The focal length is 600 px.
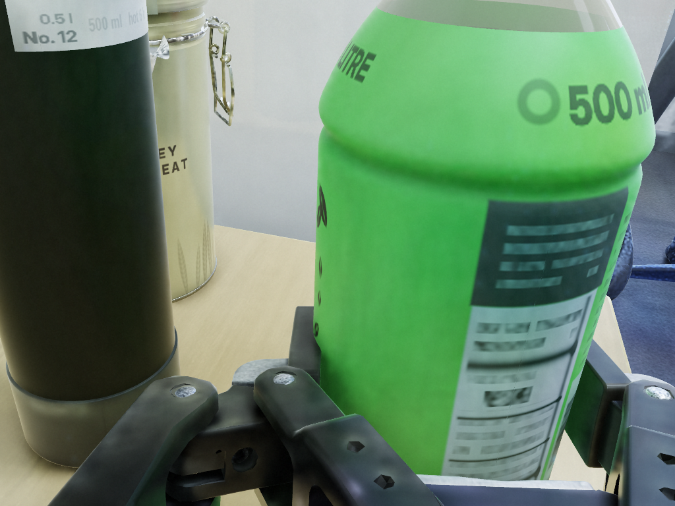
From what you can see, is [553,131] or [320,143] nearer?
[553,131]

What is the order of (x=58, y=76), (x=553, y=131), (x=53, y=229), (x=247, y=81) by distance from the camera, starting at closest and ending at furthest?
(x=553, y=131) → (x=58, y=76) → (x=53, y=229) → (x=247, y=81)

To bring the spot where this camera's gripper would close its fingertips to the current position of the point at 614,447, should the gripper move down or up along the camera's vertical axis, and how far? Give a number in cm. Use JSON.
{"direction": "down", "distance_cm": 1.8}

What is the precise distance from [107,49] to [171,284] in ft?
0.582

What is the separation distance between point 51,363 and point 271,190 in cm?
31.5

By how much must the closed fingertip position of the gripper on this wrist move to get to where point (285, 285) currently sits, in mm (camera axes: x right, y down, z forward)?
(-57, -4, 184)

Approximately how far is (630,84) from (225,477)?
0.102 metres

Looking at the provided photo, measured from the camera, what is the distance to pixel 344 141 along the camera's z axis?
0.110 m

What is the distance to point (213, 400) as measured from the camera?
0.372 ft

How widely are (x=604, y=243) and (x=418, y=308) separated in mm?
35

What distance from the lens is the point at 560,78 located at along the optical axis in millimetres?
95

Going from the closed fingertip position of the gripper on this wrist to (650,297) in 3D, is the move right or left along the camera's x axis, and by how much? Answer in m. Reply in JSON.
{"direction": "right", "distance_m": 0.893}

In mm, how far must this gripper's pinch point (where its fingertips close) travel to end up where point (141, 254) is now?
102

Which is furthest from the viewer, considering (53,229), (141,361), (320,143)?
(141,361)

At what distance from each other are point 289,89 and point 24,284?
306 millimetres

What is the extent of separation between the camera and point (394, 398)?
0.123 meters

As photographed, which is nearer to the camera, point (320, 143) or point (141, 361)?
point (320, 143)

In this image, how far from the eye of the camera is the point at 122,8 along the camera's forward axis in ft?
0.554

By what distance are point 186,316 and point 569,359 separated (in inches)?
9.44

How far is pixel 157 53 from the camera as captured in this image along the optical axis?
255mm

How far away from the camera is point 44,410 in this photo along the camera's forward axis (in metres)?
0.220

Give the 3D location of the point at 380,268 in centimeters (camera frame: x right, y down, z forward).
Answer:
(0.8, 0.3, 11.2)

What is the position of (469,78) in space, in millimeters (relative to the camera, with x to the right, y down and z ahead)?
(21, -27, 95)

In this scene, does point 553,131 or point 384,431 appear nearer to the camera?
point 553,131

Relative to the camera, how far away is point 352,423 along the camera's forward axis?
0.326 feet

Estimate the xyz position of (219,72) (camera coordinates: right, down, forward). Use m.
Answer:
(-0.091, -0.139, 0.466)

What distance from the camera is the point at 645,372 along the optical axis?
1.479 meters
